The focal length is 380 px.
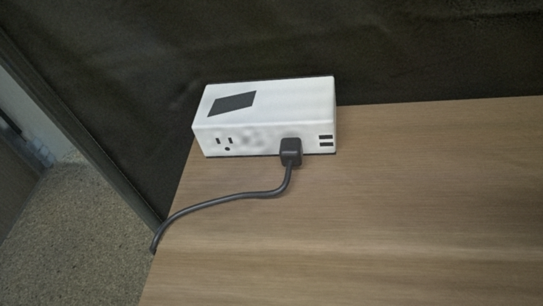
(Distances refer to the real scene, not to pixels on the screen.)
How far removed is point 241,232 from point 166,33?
22.2 centimetres

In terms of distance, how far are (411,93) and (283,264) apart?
0.872 feet

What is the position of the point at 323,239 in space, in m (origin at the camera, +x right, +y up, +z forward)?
(0.043, -0.072, 0.313)

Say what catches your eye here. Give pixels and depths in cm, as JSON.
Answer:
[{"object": "white box", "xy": [285, 103], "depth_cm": 36.3}]

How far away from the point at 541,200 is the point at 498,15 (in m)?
0.18

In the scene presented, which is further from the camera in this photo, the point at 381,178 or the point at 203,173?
the point at 203,173

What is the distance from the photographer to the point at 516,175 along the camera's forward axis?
0.32 meters

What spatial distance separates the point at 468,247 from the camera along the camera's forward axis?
288 millimetres

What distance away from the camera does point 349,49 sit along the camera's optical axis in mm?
403

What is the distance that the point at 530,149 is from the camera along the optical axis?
33.7cm

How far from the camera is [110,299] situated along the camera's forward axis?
1250 millimetres

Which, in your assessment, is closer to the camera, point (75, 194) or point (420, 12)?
point (420, 12)

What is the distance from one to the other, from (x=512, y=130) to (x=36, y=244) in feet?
5.31

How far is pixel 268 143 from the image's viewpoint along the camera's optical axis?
1.210ft

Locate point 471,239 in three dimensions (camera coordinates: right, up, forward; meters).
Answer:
(0.154, -0.066, 0.292)

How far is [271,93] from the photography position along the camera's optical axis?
1.237ft

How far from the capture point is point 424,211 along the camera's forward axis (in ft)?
1.03

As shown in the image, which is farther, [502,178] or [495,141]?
[495,141]
